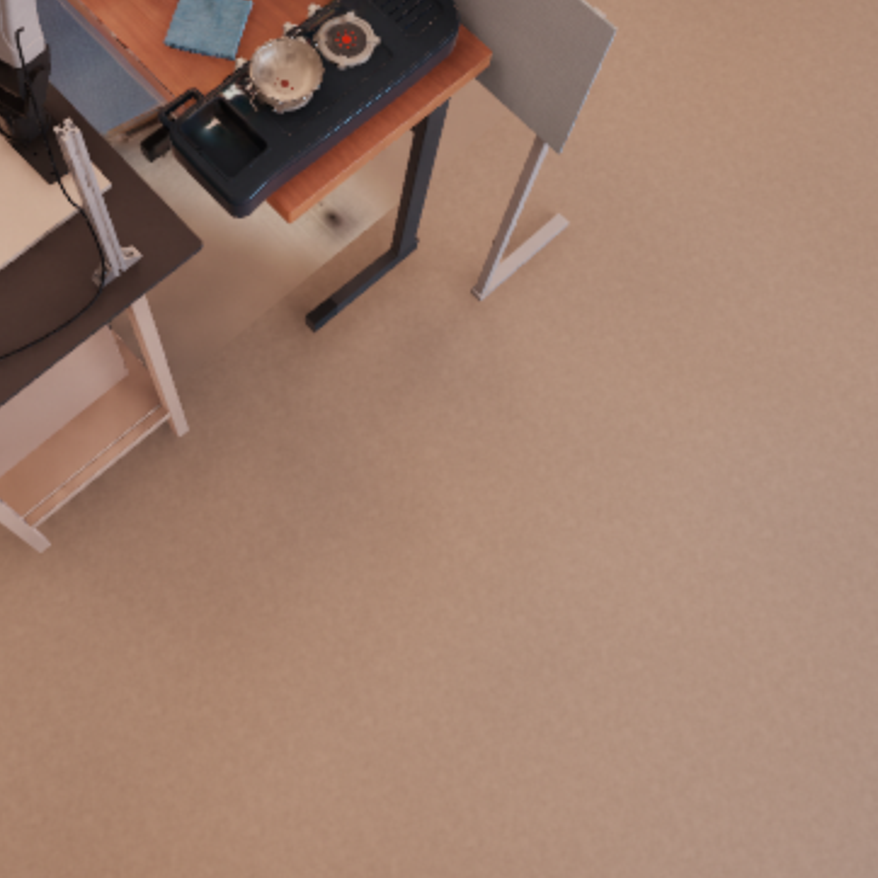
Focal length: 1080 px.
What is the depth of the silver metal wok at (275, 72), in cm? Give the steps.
Real span ≈ 9.8 cm
Edges: (252, 81), (320, 57)
Span in pixels = √((320 - 252)² + (81 - 57)²) = 72 px
Distance = focal length × real span / span in pixels = 1080 × 9.8 / 72 = 147.0 cm
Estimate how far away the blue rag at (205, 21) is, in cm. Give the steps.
Real span ≈ 10.3 cm
Edges: (174, 12), (241, 33)
Span in pixels = √((241 - 174)² + (33 - 12)²) = 70 px
Distance = focal length × real span / span in pixels = 1080 × 10.3 / 70 = 158.9 cm
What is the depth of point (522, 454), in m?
2.099
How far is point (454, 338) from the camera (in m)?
2.178
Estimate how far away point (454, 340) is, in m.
2.176
